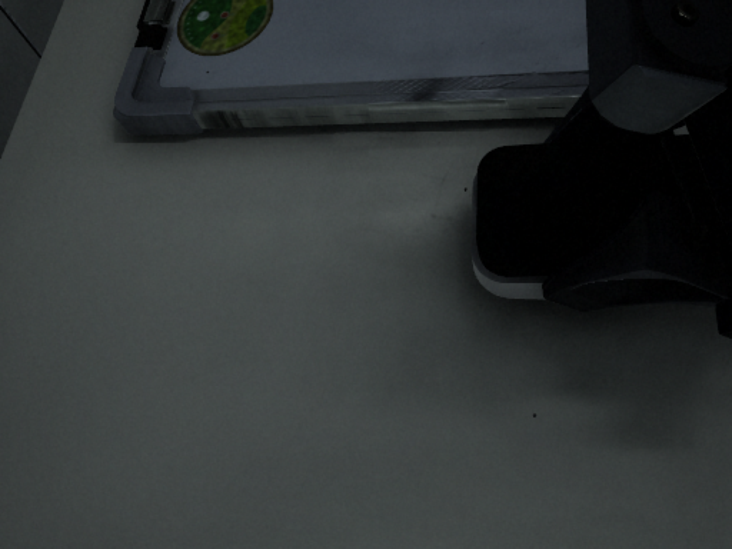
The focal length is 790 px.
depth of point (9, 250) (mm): 405
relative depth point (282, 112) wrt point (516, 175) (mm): 74
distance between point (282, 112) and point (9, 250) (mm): 158
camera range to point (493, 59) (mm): 370
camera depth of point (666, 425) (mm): 290
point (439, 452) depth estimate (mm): 305
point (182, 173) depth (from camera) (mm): 401
